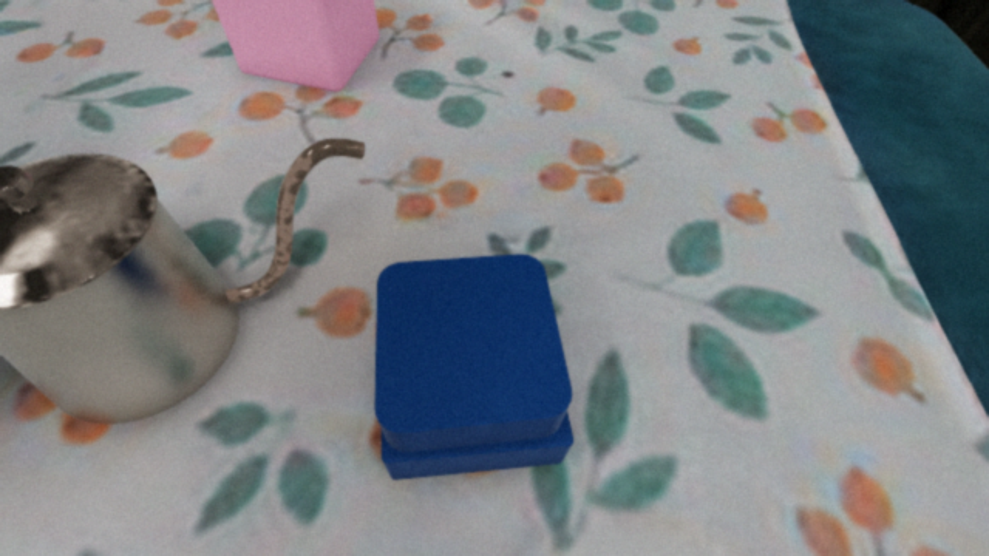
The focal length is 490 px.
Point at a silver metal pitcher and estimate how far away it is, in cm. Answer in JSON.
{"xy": [91, 368], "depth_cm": 16.4}
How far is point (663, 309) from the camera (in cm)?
23.2
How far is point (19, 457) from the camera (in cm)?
18.1
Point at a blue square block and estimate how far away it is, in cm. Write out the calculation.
Pixel: (496, 335)
Opposite edges: (459, 258), (480, 470)
Size in pixels = √((480 - 459)² + (470 - 258)²) = 213 px
True size ≈ 7.8 cm
Depth = focal length × true size / size in pixels = 490 × 7.8 / 213 = 17.9 cm
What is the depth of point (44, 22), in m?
0.351
